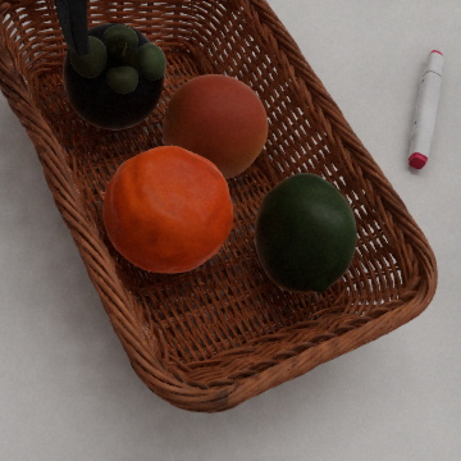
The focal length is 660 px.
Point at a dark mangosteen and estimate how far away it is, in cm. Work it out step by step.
Position in the image: (118, 74)
Opposite edges: (77, 113), (149, 41)
Size in pixels = sqrt((149 - 77)**2 + (113 - 41)**2) = 102 px
Physical size ~ 6.4 cm
Depth = focal length * physical size / size in pixels = 660 * 6.4 / 102 = 41.4 cm
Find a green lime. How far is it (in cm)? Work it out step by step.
Position in the image: (314, 238)
Opposite edges: (305, 173), (305, 293)
Size in pixels = 293 - 173 = 120 px
Physical size ~ 7.1 cm
Depth = focal length * physical size / size in pixels = 660 * 7.1 / 120 = 39.0 cm
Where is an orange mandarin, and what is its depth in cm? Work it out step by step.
Position in the image: (185, 188)
Opposite edges: (102, 209), (233, 209)
Size in pixels = 233 - 102 = 131 px
Physical size ~ 7.3 cm
Depth = focal length * physical size / size in pixels = 660 * 7.3 / 131 = 36.8 cm
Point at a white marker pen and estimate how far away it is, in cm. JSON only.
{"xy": [433, 78], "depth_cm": 60.0}
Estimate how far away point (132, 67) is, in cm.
39.0
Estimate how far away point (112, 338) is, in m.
0.379
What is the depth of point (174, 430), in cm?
36.5
